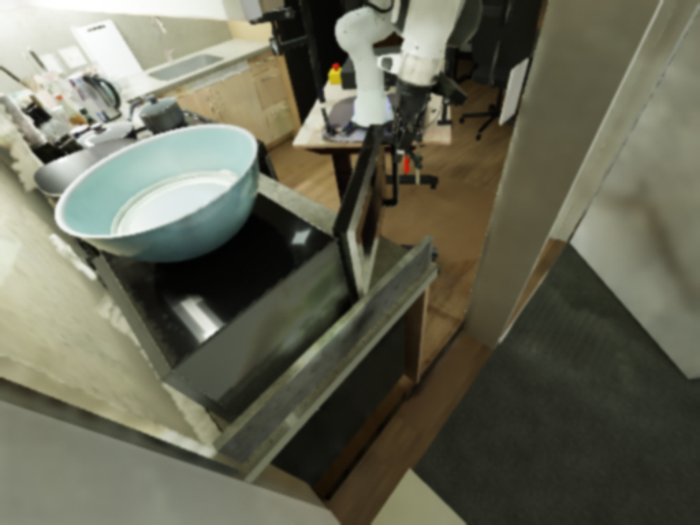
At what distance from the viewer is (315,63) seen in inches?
58.27

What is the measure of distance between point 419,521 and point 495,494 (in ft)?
0.994

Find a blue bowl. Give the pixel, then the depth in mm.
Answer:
(227, 149), 569 mm

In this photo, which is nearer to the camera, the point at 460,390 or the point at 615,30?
the point at 615,30

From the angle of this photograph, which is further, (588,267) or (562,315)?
(588,267)

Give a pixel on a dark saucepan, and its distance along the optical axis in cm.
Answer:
[174, 119], 144.7 cm

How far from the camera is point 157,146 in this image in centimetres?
56.2

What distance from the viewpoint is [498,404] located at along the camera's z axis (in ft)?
4.394

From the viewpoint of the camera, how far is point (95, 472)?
0.244 meters

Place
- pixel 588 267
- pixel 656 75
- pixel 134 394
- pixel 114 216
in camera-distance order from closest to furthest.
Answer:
pixel 134 394
pixel 114 216
pixel 656 75
pixel 588 267

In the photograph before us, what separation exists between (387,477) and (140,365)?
1.127 metres

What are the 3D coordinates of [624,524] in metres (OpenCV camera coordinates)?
(0.936, 0.894, 1.044)

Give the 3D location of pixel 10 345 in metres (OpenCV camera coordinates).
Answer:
(-0.264, 0.064, 0.238)

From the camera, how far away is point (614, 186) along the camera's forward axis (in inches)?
58.63

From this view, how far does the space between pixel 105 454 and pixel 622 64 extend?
3.250 feet

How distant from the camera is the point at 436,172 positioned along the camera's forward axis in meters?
2.541

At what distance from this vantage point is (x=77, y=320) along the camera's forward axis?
395 millimetres

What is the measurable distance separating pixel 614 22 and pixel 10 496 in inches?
38.73

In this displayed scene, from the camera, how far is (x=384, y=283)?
0.647 metres
